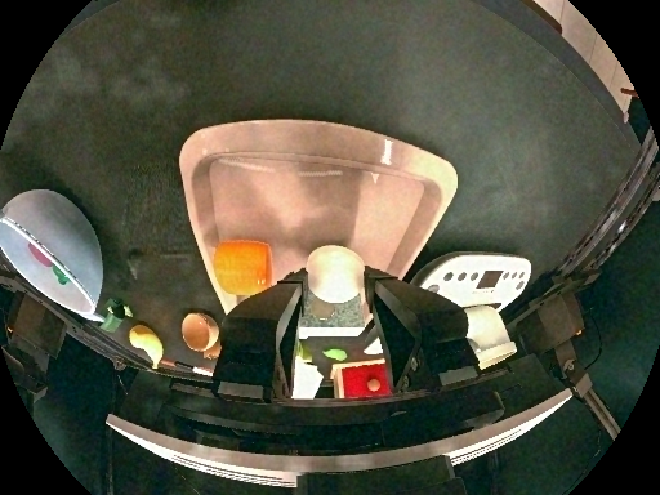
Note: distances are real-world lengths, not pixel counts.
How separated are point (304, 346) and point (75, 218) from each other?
29.7 centimetres

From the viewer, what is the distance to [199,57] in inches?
2.62

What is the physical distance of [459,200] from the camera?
0.141 meters

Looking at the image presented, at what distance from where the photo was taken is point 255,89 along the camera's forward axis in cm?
8.4

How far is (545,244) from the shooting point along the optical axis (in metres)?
0.194

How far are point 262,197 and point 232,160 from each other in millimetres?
27

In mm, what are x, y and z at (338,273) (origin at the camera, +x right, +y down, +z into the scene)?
(5, 14, 129)

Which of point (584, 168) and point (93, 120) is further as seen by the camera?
point (584, 168)

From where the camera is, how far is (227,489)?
34.7 cm

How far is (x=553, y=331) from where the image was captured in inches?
9.22

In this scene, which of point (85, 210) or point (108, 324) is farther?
point (108, 324)

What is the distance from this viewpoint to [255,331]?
0.230 ft

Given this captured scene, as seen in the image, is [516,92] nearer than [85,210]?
Yes

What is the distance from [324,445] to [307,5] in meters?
0.163

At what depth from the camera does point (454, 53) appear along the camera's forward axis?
0.072 metres

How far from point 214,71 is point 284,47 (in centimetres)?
3.2

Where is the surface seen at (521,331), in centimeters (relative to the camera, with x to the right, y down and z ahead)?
(33.0, 14.6, 29.7)
